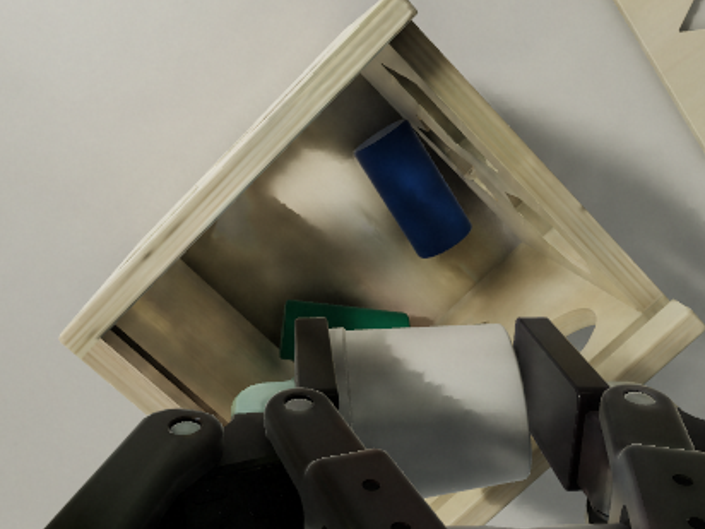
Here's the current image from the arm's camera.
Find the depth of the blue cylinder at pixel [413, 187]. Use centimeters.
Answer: 32.1 cm.
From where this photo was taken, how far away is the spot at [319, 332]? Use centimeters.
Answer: 15.5 cm.
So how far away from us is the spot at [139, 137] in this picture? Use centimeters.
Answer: 33.7 cm.
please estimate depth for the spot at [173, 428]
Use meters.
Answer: 0.114 m.
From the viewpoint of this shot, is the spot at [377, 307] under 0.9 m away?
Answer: Yes.
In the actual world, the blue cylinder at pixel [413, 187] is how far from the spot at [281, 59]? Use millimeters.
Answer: 86 mm.
